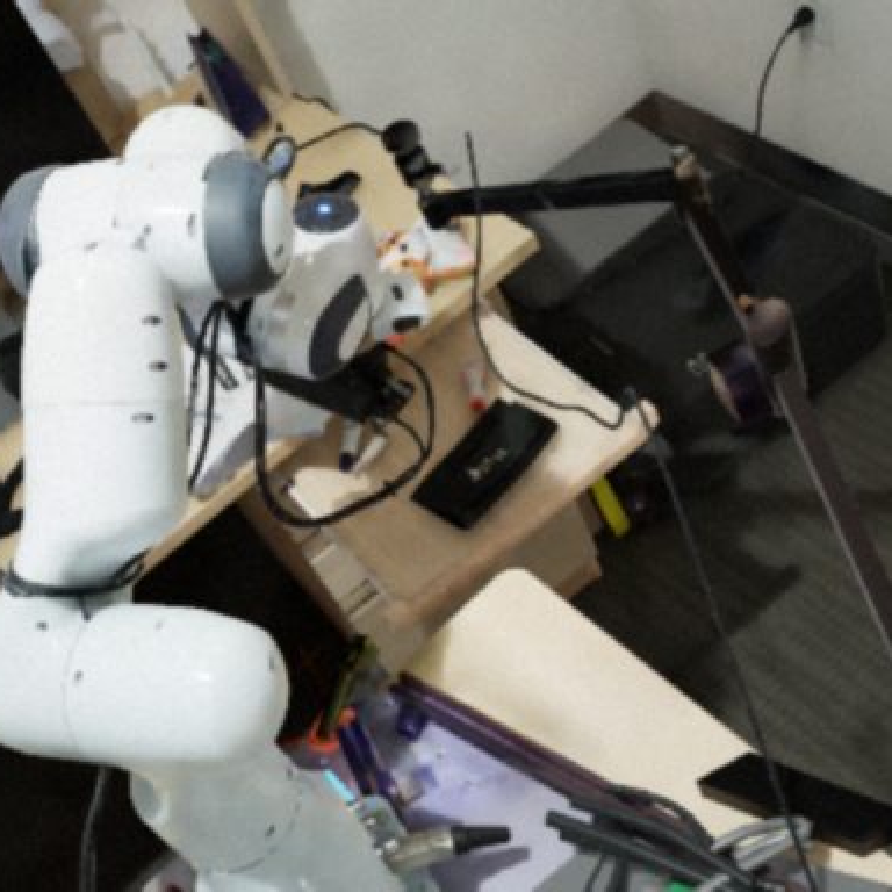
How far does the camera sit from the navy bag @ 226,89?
210 cm
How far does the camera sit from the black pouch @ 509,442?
169 cm
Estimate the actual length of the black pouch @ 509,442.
17 cm
